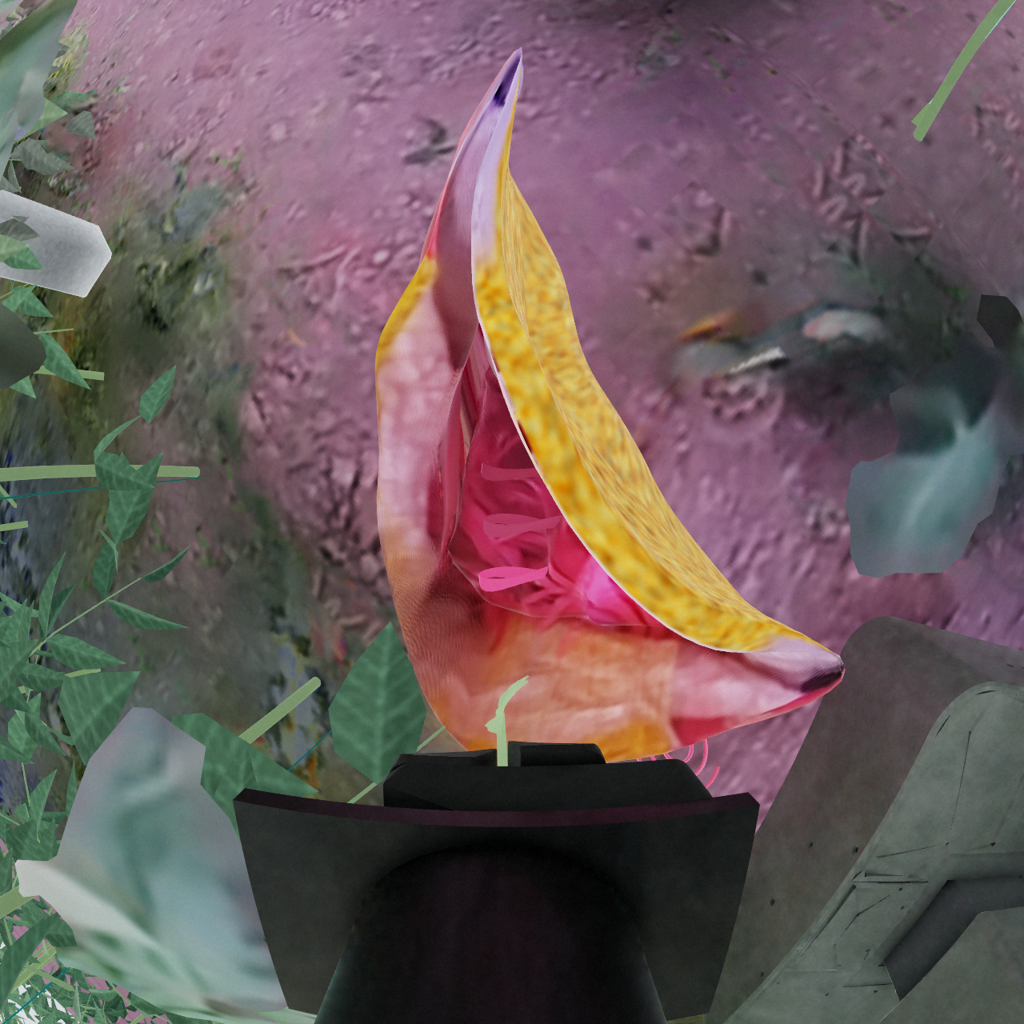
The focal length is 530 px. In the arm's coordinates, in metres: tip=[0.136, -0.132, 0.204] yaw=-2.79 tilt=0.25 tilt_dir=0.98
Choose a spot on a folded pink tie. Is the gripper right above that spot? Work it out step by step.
Folded pink tie: pixel (501, 530)
Spot straight below the gripper: (563, 609)
Offset right in the image: about -0.045 m
Offset up in the image: about 0.060 m
Image right, in the arm's axes = (cos(yaw), sin(yaw)) = (cos(-2.79), sin(-2.79)) = (-0.939, -0.344)
Image up, in the arm's axes = (-sin(yaw), cos(yaw)) = (0.344, -0.939)
Move = offset right * image right + offset up * image up = -0.045 * (-0.939, -0.344) + 0.060 * (0.344, -0.939) = (0.063, -0.041) m
Target = tip + move = (0.136, -0.132) + (0.063, -0.041) = (0.199, -0.173) m
Length of the move = sqrt(0.063^2 + (-0.041)^2) = 0.075 m
Lined up (within 0.02 m)? 0.075 >= 0.02, so no
